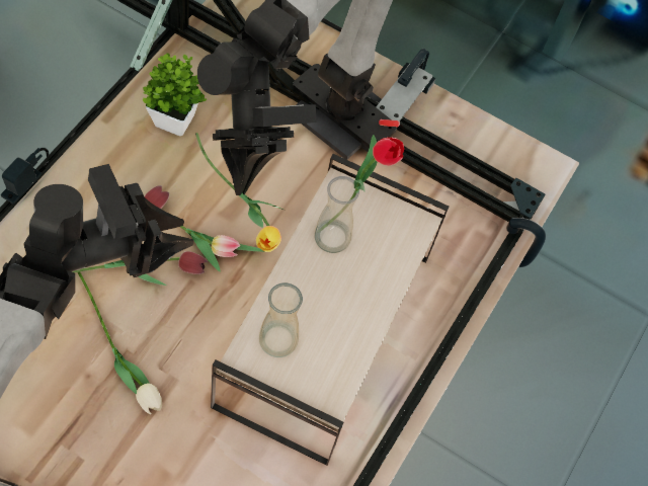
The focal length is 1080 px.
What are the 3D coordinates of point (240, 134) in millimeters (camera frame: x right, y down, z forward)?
(-119, -155, 1544)

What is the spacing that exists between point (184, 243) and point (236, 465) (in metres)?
0.405

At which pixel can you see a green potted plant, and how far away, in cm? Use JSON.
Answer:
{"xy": [172, 97], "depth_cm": 183.4}

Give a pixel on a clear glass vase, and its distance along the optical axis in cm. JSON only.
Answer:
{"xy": [279, 341], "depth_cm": 153.4}

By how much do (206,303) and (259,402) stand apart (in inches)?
7.56

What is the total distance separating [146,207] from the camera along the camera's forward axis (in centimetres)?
138.7

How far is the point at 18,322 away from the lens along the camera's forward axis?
1.235m

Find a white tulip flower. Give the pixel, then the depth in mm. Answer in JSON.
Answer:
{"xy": [149, 392], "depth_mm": 1655}

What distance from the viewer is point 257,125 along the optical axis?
1.490 metres

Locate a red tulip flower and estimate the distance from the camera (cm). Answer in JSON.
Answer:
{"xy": [394, 151], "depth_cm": 143.4}

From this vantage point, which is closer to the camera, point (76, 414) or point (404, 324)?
point (76, 414)

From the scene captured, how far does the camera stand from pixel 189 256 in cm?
177.1

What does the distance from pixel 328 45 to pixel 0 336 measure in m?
1.037

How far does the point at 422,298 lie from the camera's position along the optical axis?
71.67 inches

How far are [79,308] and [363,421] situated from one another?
1.616 ft

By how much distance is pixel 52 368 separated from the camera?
1693mm

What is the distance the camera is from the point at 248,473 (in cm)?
164.6

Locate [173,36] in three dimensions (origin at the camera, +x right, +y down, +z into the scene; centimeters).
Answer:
(-28.2, -38.7, 202.9)

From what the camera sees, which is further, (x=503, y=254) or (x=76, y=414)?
(x=503, y=254)

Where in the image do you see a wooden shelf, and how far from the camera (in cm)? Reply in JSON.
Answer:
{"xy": [366, 278], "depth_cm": 165.9}

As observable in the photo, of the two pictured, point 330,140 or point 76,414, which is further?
point 330,140

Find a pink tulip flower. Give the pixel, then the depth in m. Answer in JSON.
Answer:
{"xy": [220, 245], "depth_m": 1.791}

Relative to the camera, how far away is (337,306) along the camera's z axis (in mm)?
1631
